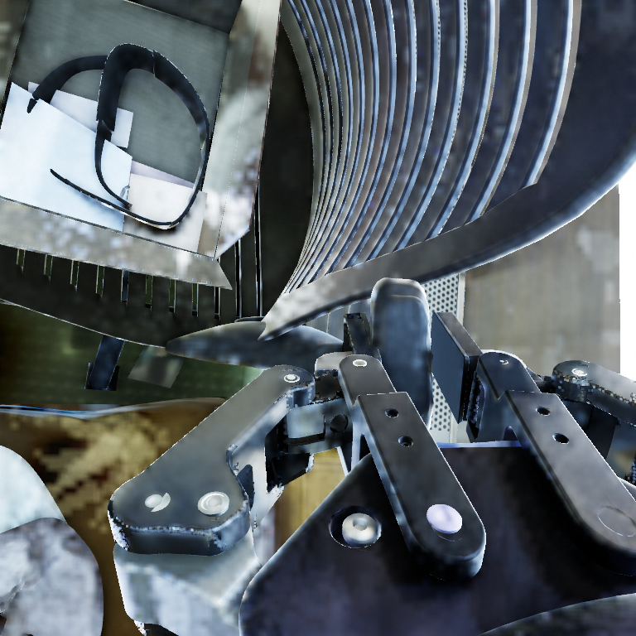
What's the distance between pixel (283, 235) and pixel (248, 590)? I need it in cm. Answer in JSON.
Answer:
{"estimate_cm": 56.4}
Kindly provide the distance between pixel (225, 126) and pixel (347, 149). I need it in cm. Answer in JSON.
Answer:
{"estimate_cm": 14.5}
camera distance: pixel (470, 226) less than pixel (225, 126)? Answer in JSON.
Answer:
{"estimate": true}
Give an estimate of the distance between pixel (576, 320) and pixel (288, 515). I need it in cm. Answer in JSON.
Answer:
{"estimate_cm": 27.6}
